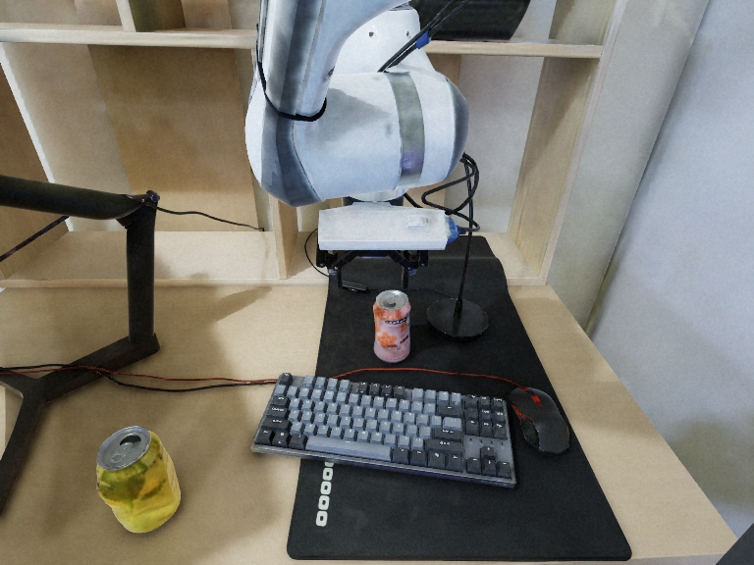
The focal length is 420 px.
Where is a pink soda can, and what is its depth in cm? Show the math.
Pixel: (398, 306)
Opposite edges: (391, 290), (391, 362)
Size in the image = 362 - 290 = 72 px
True size: about 12.7 cm
Depth = focal length * true size / size in the image = 420 * 12.7 / 72 = 74.1 cm
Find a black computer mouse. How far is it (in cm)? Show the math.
Pixel: (542, 413)
Opposite edges: (528, 387), (556, 456)
Size in the image = sqrt((556 - 528)^2 + (456 - 387)^2) = 74 px
True size: about 10.9 cm
Depth = focal length * true size / size in the image = 420 * 10.9 / 74 = 61.9 cm
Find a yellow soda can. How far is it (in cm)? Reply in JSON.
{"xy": [129, 457], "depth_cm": 44.8}
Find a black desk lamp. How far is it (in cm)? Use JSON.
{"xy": [468, 321], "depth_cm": 81.5}
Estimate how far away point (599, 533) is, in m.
0.505
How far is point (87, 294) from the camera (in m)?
0.895
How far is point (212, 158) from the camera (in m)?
1.019
